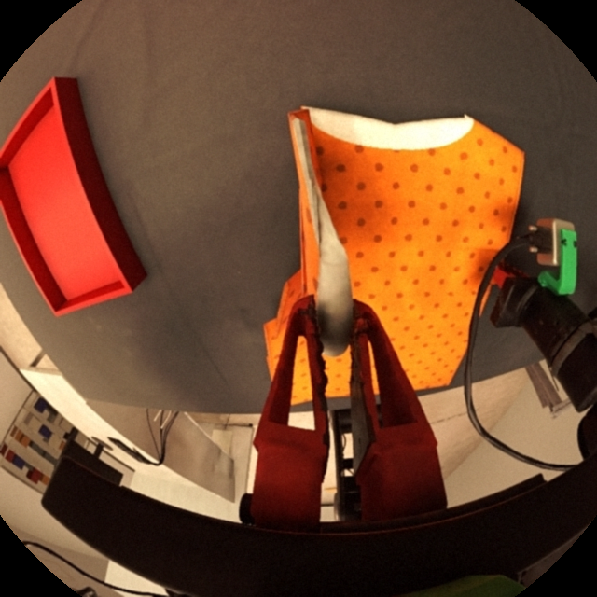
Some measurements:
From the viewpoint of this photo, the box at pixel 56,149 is eighteen centimetres away.
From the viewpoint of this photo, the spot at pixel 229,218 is twenty-five centimetres away.
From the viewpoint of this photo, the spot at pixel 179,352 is thirty-seven centimetres away.
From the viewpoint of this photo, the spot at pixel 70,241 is twenty-five centimetres away.
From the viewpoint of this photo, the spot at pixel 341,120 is eighteen centimetres away.
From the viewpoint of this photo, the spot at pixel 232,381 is forty centimetres away.
